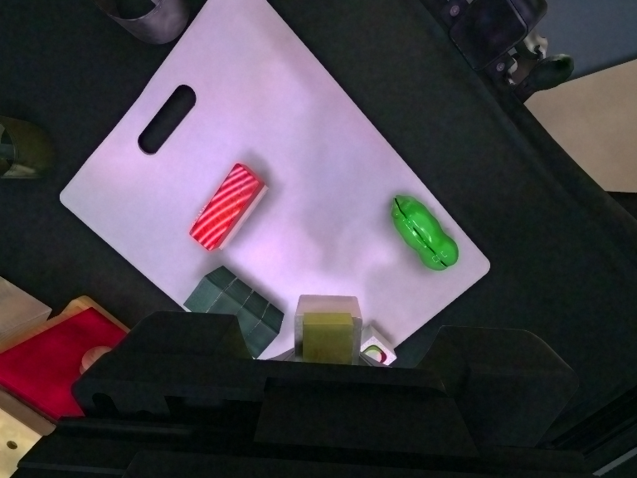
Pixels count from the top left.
For the spot at [298, 343] and the dark green seaweed roll located at [202, 291], whose distance to the camera is larger? Answer in a sentence. Between the spot at [298, 343] and the dark green seaweed roll located at [202, 291], the greater distance from the camera belongs to the dark green seaweed roll located at [202, 291].
For the small round grey container located at [170, 21] and the spot at [306, 356], whose distance to the camera is larger? Answer in a sentence. Between the small round grey container located at [170, 21] and the spot at [306, 356], the greater distance from the camera belongs to the small round grey container located at [170, 21].
For the green handled ring located at [40, 158] and the spot at [323, 338], whose distance to the camera is larger? Answer in a sentence. Between the green handled ring located at [40, 158] and the spot at [323, 338], the greater distance from the camera belongs to the green handled ring located at [40, 158].
dist the spot at [323, 338] to the dark green seaweed roll located at [202, 291]? Give it in centimetres. No need to be exact. Answer in a sentence. The segment joining the spot at [323, 338] and the dark green seaweed roll located at [202, 291] has a length of 15 cm.
Compute the depth of the spot at [25, 363] in camera coordinates. Give it in centimetres. No need to be exact. Answer in a sentence. The depth of the spot at [25, 363] is 19 cm.
I'd like the distance from the camera to the spot at [55, 392]. Give it in centimetres. No need to be exact. Answer in a sentence. Seen from the camera, the spot at [55, 392] lies at a depth of 19 cm.
